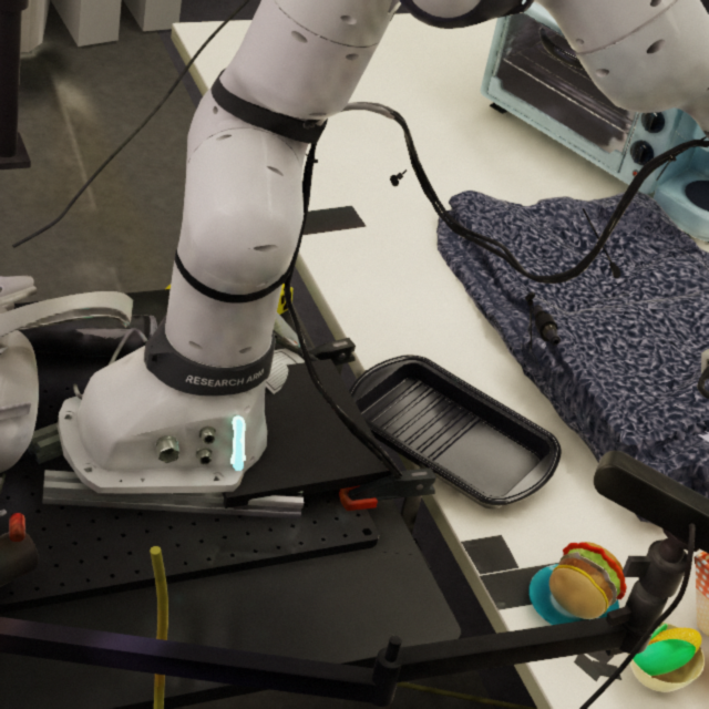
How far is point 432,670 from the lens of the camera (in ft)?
4.30

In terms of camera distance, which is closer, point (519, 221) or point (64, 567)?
point (64, 567)

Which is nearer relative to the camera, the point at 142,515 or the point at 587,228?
the point at 142,515

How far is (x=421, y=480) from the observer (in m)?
1.76

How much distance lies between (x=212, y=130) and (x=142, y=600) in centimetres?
47.3

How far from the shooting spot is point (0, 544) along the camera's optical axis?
5.079 ft

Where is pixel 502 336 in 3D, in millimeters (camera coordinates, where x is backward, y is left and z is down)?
(-2064, -188, -23)

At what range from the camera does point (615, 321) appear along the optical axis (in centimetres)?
200.5

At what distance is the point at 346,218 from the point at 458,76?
1.517 feet

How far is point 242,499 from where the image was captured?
1.70 m

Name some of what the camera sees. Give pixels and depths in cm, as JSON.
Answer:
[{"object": "toy burger", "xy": [575, 587], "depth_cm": 168.3}, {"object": "black baking tray", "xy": [455, 435], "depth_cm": 191.6}]

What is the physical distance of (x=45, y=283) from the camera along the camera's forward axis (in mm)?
3239

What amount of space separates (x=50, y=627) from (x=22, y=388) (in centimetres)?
44.4

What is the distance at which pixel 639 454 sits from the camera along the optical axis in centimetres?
185.3

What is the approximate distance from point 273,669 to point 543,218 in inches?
42.51

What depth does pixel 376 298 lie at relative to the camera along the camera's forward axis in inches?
82.58

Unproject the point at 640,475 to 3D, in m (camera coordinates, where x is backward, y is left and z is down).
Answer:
(-1.282, -0.226, 0.096)

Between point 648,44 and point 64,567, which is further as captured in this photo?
point 64,567
